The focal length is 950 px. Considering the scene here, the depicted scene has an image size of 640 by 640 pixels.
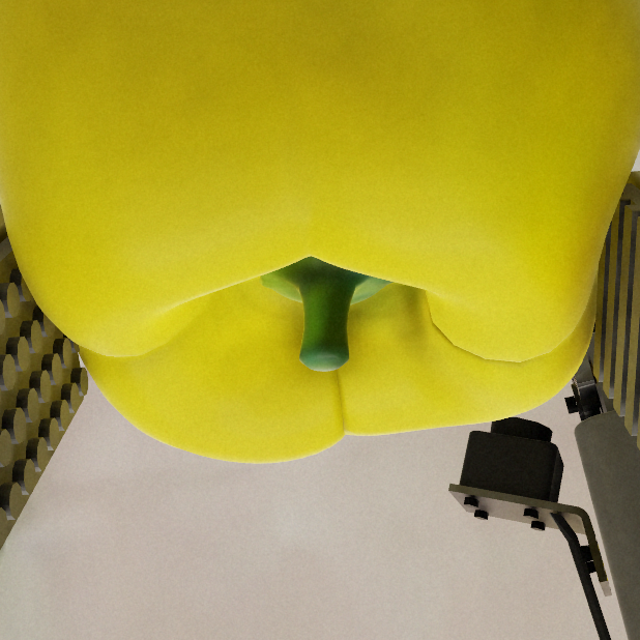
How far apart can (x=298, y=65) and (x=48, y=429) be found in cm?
4.3

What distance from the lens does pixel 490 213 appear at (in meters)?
0.075

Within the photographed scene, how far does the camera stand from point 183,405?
10.7 centimetres

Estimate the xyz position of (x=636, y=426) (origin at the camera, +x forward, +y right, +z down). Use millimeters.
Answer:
(92, 31, 10)

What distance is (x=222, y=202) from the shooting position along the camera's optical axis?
0.243 ft

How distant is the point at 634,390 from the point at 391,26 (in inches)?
1.66

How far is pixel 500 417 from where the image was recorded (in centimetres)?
11.3

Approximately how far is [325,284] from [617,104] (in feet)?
0.110

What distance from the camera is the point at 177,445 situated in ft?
0.372

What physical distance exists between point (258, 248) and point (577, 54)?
3.1 cm

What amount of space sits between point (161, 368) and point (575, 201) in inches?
1.84

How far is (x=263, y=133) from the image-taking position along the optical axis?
0.073m

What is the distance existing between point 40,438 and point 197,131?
0.035 m

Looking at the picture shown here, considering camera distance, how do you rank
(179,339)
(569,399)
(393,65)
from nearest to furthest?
(393,65) < (179,339) < (569,399)

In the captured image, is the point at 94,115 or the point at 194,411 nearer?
the point at 94,115

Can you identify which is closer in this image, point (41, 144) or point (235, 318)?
point (41, 144)

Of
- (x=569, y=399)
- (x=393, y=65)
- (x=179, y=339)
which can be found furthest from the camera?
(x=569, y=399)

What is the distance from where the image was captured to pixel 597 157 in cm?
8.0

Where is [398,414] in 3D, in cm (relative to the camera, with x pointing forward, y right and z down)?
(11.2, 0.9, 1.1)

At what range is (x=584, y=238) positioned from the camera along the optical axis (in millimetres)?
82

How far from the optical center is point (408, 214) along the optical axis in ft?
0.244

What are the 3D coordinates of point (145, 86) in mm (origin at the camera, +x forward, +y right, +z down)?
(72, -13, -18)

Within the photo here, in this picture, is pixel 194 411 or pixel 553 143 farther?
pixel 194 411
